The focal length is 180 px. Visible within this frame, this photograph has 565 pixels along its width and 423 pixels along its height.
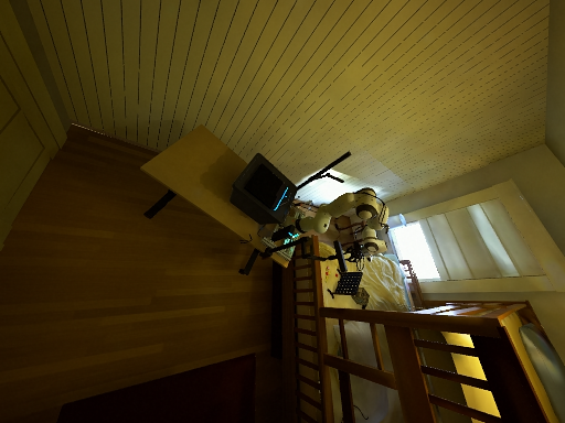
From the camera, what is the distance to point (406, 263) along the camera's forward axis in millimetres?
2770

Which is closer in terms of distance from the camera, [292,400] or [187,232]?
[292,400]

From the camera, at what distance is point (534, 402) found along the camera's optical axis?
58.2 centimetres

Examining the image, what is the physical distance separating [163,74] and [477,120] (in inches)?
107.34

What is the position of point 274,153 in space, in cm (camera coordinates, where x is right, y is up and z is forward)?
(-9.3, 65.2, 200.1)

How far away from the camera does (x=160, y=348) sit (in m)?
1.410

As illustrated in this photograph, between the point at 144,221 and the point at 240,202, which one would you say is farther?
the point at 144,221

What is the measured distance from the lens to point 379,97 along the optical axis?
145.4 cm

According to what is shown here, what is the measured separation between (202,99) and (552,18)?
224.7cm

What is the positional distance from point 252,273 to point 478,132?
284.3cm

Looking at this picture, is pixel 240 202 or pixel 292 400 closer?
pixel 240 202

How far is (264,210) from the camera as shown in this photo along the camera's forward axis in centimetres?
120.1

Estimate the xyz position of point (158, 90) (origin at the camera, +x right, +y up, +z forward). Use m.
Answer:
(-0.938, 0.913, 1.344)

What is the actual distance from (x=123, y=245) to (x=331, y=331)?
74.22 inches

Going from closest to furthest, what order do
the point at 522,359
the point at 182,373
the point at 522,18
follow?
1. the point at 182,373
2. the point at 522,18
3. the point at 522,359

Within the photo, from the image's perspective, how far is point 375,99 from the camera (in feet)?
4.823

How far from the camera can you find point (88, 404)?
2.222 feet

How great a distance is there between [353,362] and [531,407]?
26.37 inches

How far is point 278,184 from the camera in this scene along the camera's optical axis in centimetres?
132.4

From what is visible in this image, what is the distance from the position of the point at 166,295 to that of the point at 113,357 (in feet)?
1.491

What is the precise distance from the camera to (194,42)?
1094 millimetres

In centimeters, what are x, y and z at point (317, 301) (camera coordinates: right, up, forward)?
(26.7, -69.1, 136.6)

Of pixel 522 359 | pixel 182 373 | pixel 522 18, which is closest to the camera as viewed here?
pixel 182 373
